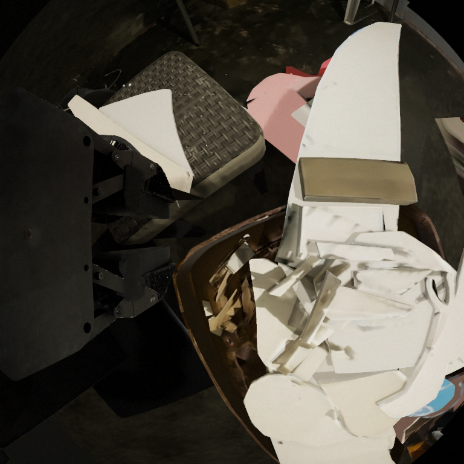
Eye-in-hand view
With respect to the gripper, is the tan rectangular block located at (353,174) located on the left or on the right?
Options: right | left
right
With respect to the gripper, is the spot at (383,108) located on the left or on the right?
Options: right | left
right
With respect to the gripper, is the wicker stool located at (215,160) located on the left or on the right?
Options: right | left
right
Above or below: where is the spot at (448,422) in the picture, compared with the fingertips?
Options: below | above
below
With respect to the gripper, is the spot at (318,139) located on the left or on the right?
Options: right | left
right
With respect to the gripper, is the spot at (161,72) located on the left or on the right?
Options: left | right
left
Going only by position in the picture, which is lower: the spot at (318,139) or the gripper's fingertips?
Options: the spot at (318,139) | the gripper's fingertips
the gripper's fingertips
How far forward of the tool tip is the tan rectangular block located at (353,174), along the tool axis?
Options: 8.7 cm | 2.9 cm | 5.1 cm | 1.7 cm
8.7 cm
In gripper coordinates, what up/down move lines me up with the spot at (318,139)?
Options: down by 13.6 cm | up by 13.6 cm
up by 13.6 cm
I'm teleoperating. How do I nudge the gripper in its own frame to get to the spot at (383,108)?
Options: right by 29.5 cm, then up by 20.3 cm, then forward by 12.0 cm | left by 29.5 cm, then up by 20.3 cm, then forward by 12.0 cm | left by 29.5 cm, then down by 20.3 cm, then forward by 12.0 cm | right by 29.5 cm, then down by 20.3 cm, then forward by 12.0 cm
right by 29.5 cm, then up by 20.3 cm, then forward by 12.0 cm
